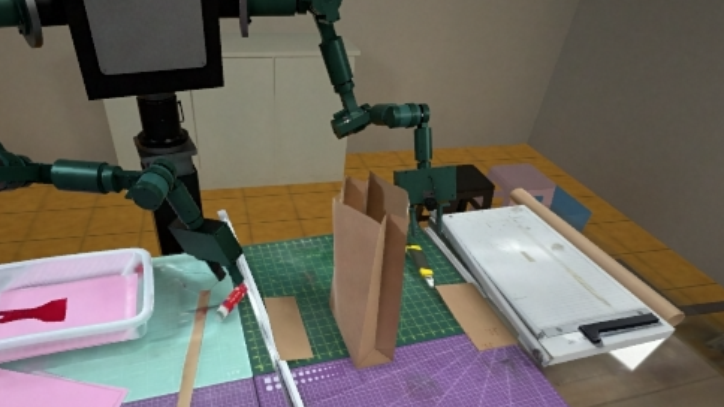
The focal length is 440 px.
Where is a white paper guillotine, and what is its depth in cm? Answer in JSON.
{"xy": [527, 276], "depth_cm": 114.3}
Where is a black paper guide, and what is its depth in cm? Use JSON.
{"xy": [611, 325], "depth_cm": 99.7}
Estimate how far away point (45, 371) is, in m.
0.905
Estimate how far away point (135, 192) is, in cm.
77.9
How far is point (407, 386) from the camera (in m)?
0.910
